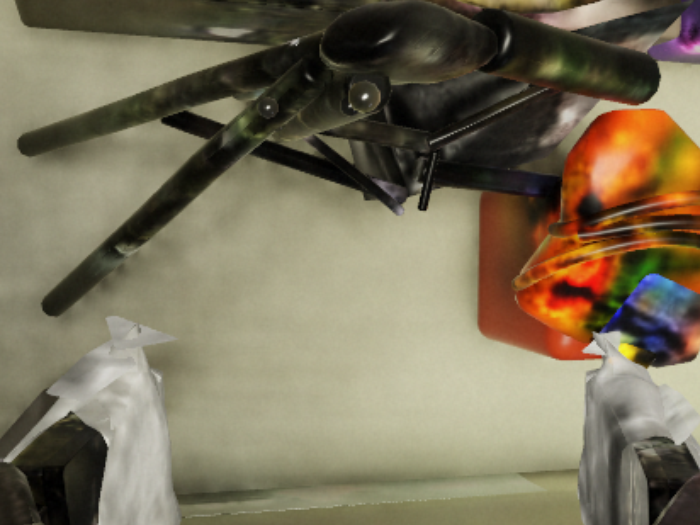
farther from camera (the small black tripod at x=551, y=56 vs point x=21, y=372) - point x=21, y=372
true distance the small black tripod at x=551, y=56 to point x=21, y=372 - 0.26 m
distance from camera to point x=587, y=172 - 0.34 m
